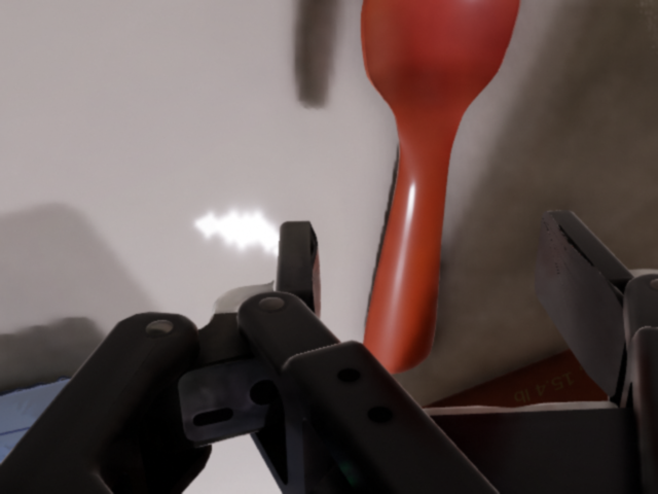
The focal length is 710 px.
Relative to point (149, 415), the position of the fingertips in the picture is higher.
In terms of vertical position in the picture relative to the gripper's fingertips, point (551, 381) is further down.
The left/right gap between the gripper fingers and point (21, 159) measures 9.9 cm to the left.
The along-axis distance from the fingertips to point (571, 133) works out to 1.9 cm.
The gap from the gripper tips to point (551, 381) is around 9.8 cm.
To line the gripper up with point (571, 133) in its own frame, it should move 4.0 cm to the right and 2.3 cm up.
